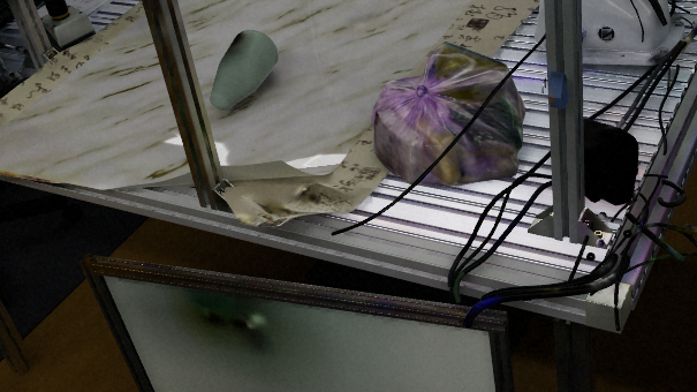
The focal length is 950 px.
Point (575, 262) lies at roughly 1.08 m from the camera.
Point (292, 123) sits 1.43 m from the camera.
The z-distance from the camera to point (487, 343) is 1.14 m.
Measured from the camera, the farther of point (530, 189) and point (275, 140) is point (275, 140).
